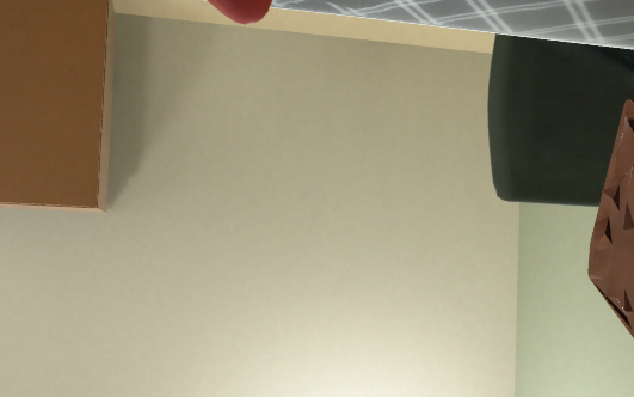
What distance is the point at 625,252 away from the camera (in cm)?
8.5

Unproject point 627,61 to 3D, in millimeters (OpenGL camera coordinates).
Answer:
(344, 151, -768)

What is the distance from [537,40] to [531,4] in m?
0.218

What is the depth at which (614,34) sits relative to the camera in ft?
1.922

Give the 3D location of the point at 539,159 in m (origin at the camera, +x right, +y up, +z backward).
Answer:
(0.243, 0.042, -0.757)

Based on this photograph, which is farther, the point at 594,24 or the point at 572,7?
the point at 594,24

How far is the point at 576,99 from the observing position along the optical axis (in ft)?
2.483

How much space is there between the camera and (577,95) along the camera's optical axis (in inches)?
29.77

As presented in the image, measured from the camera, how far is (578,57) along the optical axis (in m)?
0.749

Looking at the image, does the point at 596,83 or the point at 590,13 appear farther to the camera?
the point at 596,83

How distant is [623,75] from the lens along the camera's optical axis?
77.0 cm

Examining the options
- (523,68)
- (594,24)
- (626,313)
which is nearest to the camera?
(626,313)

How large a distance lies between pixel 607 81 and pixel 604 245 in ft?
2.443

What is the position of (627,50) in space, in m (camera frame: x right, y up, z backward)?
(0.343, 0.163, -0.766)

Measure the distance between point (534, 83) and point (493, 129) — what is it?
6.4cm

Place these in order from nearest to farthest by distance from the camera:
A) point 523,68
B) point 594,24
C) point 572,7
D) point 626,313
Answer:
point 626,313 → point 572,7 → point 594,24 → point 523,68

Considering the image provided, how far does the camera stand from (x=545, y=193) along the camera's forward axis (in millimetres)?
774

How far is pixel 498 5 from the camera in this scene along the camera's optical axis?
0.528m

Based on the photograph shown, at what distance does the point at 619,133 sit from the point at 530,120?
27.04 inches

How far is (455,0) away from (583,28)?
12.7cm

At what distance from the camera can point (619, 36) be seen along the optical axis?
0.592 meters

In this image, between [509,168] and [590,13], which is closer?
[590,13]

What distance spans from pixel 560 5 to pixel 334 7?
171mm
